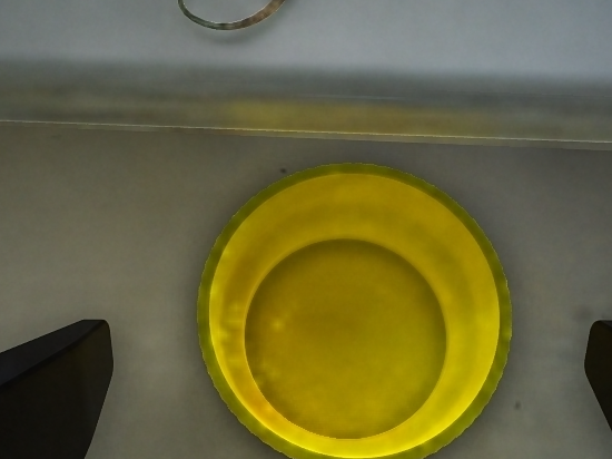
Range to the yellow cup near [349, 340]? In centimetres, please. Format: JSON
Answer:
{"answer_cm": 14.0}
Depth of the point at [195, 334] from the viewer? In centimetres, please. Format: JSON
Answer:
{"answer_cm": 14.4}
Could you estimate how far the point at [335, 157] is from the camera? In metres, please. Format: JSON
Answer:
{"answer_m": 0.161}
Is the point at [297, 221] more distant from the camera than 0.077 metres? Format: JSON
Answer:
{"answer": true}
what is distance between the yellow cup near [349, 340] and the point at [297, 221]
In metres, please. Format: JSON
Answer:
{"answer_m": 0.031}
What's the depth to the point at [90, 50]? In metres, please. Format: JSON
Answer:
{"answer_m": 0.086}
